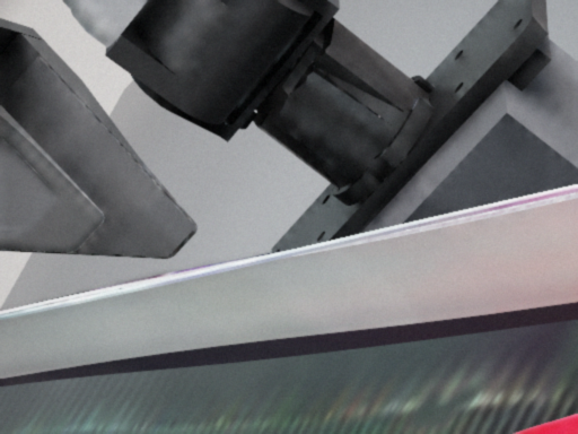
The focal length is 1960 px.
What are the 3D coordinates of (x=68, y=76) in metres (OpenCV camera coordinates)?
(-0.063, -0.040, 0.562)

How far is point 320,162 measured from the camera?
35.97 inches

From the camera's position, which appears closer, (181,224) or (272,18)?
(181,224)

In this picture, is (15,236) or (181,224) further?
(181,224)

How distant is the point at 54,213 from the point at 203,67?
39.2 centimetres

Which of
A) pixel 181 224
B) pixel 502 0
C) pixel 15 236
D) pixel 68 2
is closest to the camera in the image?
pixel 15 236

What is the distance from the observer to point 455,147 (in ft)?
2.865

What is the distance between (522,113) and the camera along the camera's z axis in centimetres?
85.5

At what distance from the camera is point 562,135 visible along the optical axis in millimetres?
871

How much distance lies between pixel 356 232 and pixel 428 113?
65 millimetres

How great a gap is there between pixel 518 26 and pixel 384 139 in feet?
0.263

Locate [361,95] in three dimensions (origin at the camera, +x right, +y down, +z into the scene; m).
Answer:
(0.033, -0.055, 0.897)

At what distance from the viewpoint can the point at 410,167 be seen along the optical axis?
89.8 cm

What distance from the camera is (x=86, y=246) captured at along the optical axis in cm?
54.5

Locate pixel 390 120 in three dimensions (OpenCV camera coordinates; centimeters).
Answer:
(4.6, -4.4, 89.8)

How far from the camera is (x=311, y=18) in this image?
892mm

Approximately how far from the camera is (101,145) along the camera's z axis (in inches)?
21.52

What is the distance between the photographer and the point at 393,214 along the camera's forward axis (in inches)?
35.04

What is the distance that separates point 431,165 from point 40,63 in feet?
1.175

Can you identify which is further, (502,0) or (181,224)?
(502,0)

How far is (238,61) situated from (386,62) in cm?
8.5

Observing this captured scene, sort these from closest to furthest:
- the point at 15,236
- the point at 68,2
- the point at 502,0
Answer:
the point at 15,236
the point at 68,2
the point at 502,0

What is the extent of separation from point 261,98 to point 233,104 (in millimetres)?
19
